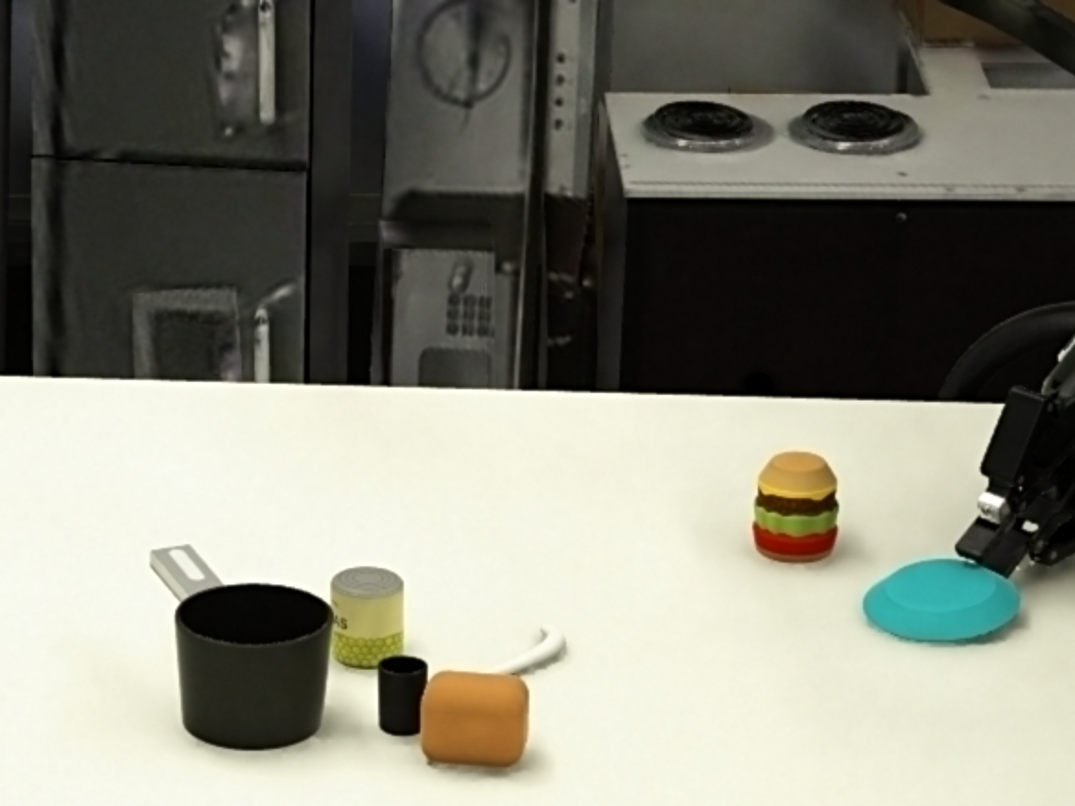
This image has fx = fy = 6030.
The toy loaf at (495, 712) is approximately 0.06m in width.
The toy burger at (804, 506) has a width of 0.05m.
